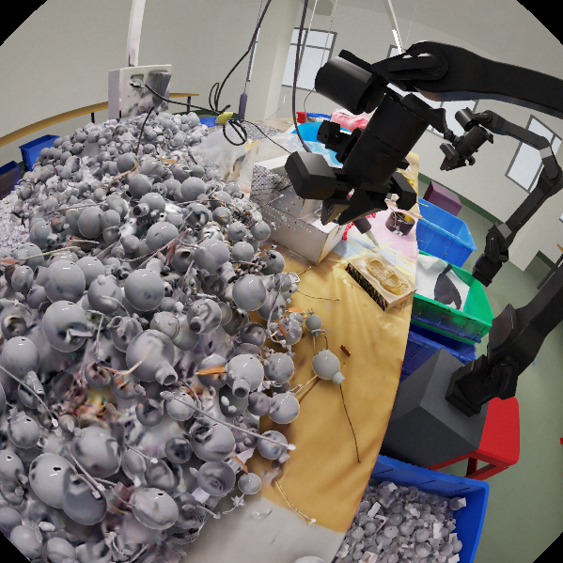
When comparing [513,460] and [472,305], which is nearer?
[513,460]

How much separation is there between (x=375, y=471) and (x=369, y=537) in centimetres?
14.8

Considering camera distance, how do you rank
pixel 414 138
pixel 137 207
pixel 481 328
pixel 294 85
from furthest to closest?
pixel 481 328 → pixel 294 85 → pixel 137 207 → pixel 414 138

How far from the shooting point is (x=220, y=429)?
168 millimetres

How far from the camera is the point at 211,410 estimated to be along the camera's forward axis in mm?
197

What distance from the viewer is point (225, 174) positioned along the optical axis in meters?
0.67

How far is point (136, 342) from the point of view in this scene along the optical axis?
0.508 ft

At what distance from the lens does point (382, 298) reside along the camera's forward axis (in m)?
0.42

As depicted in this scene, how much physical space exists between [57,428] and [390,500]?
590 millimetres

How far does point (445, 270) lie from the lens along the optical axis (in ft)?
3.47

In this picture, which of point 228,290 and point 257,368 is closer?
point 257,368

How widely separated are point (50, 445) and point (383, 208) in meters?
0.43

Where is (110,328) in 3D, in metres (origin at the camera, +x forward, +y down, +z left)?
(0.159, 0.034, 0.127)

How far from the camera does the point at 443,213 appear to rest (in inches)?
57.57

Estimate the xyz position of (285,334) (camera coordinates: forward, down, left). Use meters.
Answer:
(0.294, 0.061, -0.004)

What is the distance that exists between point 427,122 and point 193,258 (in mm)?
271

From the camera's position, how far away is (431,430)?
0.994 feet
